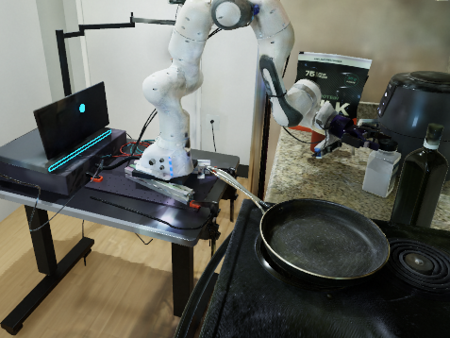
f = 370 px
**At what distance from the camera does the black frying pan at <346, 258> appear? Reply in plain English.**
The black frying pan at <346, 258> sits 82.0 centimeters from the camera.

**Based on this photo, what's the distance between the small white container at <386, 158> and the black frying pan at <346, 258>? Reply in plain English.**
The real-world distance between the small white container at <386, 158> and the black frying pan at <346, 258> is approximately 42.4 centimeters.

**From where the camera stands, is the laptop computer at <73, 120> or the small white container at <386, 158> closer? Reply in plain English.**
Looking at the laptop computer at <73, 120> and the small white container at <386, 158>, what sits nearer the lens is the small white container.

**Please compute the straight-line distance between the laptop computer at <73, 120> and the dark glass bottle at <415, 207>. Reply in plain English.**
Between the laptop computer at <73, 120> and the dark glass bottle at <415, 207>, the distance is 115.2 centimeters.

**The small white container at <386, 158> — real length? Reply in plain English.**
The real-world length of the small white container at <386, 158> comes to approximately 17.6 centimeters.

